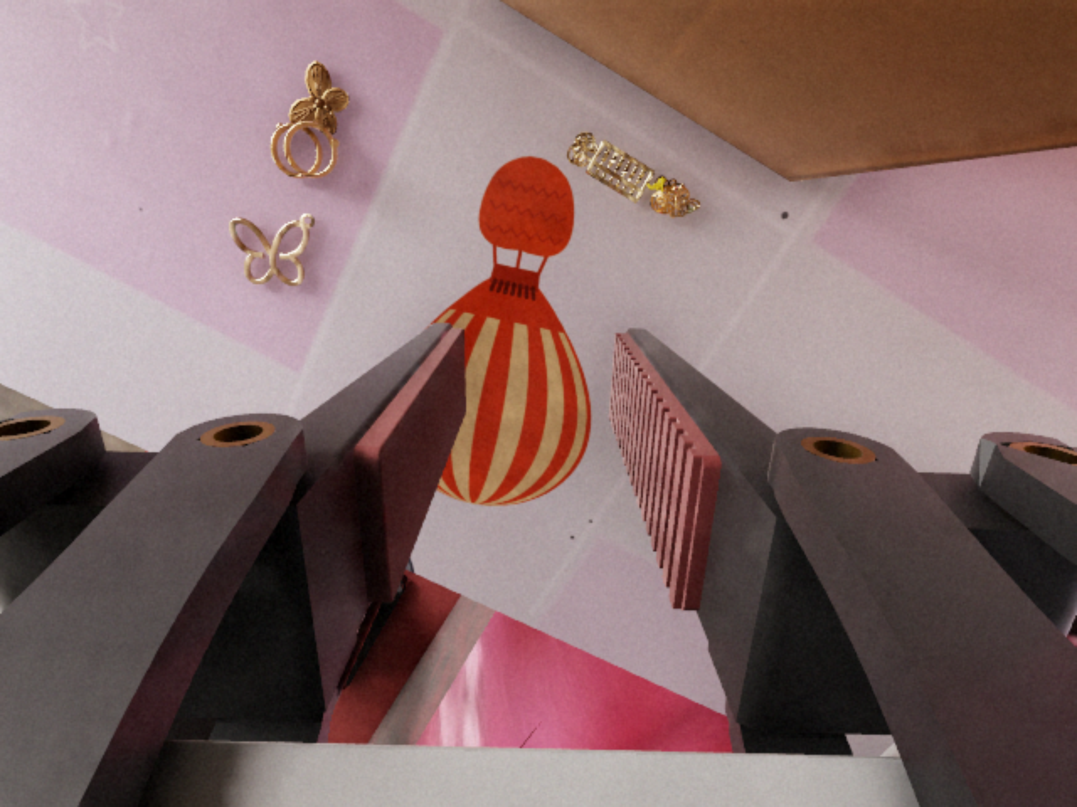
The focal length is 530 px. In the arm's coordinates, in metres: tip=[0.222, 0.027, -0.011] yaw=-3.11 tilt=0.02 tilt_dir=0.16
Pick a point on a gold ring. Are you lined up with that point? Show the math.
Gold ring: at (288, 152)
Where the gripper would land: (540, 351)
Error right in the image ≈ -0.061 m
Error up in the image ≈ 0.049 m
Image right, in the arm's axes = (cos(yaw), sin(yaw)) = (cos(-3.11), sin(-3.11)) = (-1.000, -0.032)
Image up, in the arm's axes = (-sin(yaw), cos(yaw)) = (0.032, -1.000)
Move = error right × image right + error up × image up = -0.061 × (-1.000, -0.032) + 0.049 × (0.032, -1.000) = (0.063, -0.047) m
Target = tip + move = (0.222, 0.027) + (0.063, -0.047) = (0.285, -0.020) m
Distance to move = √(0.063² + (-0.047)²) = 0.079 m
Lined up (within 0.02 m)? 0.079 ≥ 0.02, so no
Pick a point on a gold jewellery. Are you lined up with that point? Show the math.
Gold jewellery: at (663, 180)
Where the gripper would land: (540, 351)
Error right in the image ≈ 0.029 m
Error up in the image ≈ 0.045 m
Image right, in the arm's axes = (cos(yaw), sin(yaw)) = (cos(-3.11), sin(-3.11)) = (-1.000, -0.032)
Image up, in the arm's axes = (-sin(yaw), cos(yaw)) = (0.032, -1.000)
Move = error right × image right + error up × image up = 0.029 × (-1.000, -0.032) + 0.045 × (0.032, -1.000) = (-0.028, -0.046) m
Target = tip + move = (0.222, 0.027) + (-0.028, -0.046) = (0.194, -0.019) m
Distance to move = √((-0.028)² + (-0.046)²) = 0.054 m
Lined up (within 0.02 m)? 0.054 ≥ 0.02, so no
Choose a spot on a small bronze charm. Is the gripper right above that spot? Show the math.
Small bronze charm: at (322, 96)
Where the gripper would land: (540, 351)
Error right in the image ≈ -0.054 m
Error up in the image ≈ 0.062 m
Image right, in the arm's axes = (cos(yaw), sin(yaw)) = (cos(-3.11), sin(-3.11)) = (-1.000, -0.032)
Image up, in the arm's axes = (-sin(yaw), cos(yaw)) = (0.032, -1.000)
Move = error right × image right + error up × image up = -0.054 × (-1.000, -0.032) + 0.062 × (0.032, -1.000) = (0.056, -0.060) m
Target = tip + move = (0.222, 0.027) + (0.056, -0.060) = (0.278, -0.033) m
Distance to move = √(0.056² + (-0.060)²) = 0.082 m
Lined up (within 0.02 m)? 0.082 ≥ 0.02, so no
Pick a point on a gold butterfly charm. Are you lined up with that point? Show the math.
Gold butterfly charm: at (273, 254)
Where the gripper would land: (540, 351)
Error right in the image ≈ -0.071 m
Error up in the image ≈ 0.024 m
Image right, in the arm's axes = (cos(yaw), sin(yaw)) = (cos(-3.11), sin(-3.11)) = (-1.000, -0.032)
Image up, in the arm's axes = (-sin(yaw), cos(yaw)) = (0.032, -1.000)
Move = error right × image right + error up × image up = -0.071 × (-1.000, -0.032) + 0.024 × (0.032, -1.000) = (0.072, -0.022) m
Target = tip + move = (0.222, 0.027) + (0.072, -0.022) = (0.294, 0.005) m
Distance to move = √(0.072² + (-0.022)²) = 0.075 m
Lined up (within 0.02 m)? 0.075 ≥ 0.02, so no
